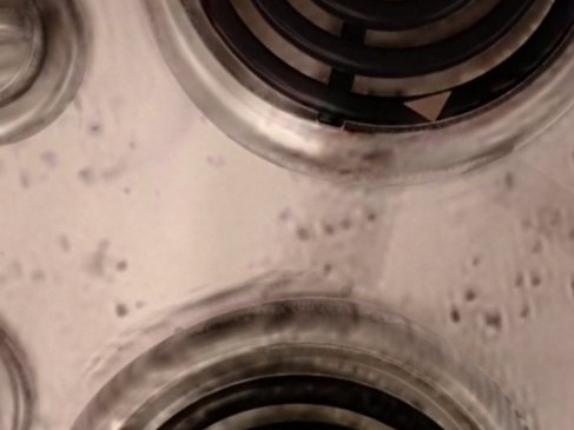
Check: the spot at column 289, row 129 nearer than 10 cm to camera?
No
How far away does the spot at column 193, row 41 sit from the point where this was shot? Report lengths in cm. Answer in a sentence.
The range from the camera to the spot at column 193, row 41 is 19.1 cm.
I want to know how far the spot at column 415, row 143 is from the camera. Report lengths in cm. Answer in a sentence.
The distance from the camera to the spot at column 415, row 143 is 18.7 cm.
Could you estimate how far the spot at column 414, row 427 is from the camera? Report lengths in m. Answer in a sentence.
Relative to the camera, the spot at column 414, row 427 sits at a depth of 0.176 m.
